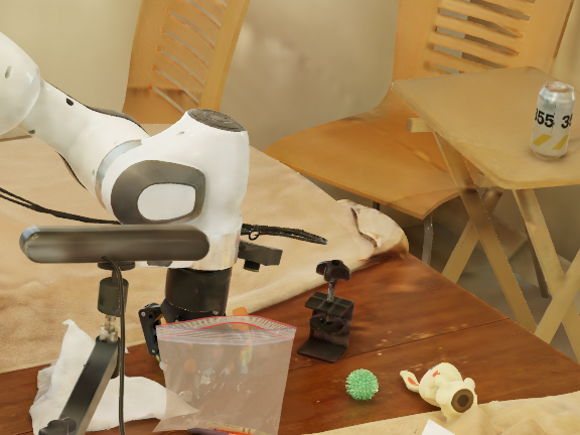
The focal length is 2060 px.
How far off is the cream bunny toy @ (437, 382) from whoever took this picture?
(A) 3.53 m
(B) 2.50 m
(B) 2.50 m

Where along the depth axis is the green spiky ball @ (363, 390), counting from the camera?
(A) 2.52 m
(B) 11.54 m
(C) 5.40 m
(A) 2.52 m

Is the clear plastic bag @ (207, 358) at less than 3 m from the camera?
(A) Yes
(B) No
(A) Yes

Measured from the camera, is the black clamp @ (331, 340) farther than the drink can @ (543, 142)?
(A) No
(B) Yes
(A) No

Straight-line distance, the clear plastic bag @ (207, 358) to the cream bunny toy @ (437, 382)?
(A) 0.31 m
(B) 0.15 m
(A) 0.31 m

